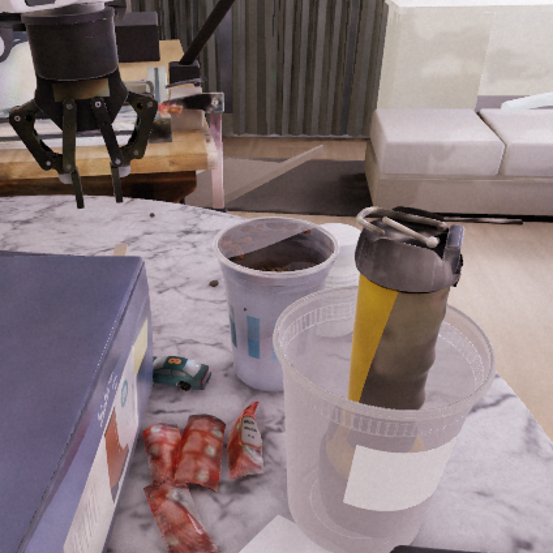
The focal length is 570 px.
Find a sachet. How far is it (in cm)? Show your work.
Location: (166, 457)
Opposite edges: (147, 455), (178, 450)
Span in pixels = √((178 − 147)² + (455 − 450)²) = 31 px
Physical span ≈ 2.3 cm
Distance = focal length × physical span ÷ span in pixels = 570 × 2.3 ÷ 31 = 42.3 cm
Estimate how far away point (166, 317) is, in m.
0.581
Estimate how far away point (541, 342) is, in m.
1.739
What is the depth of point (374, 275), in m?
0.273
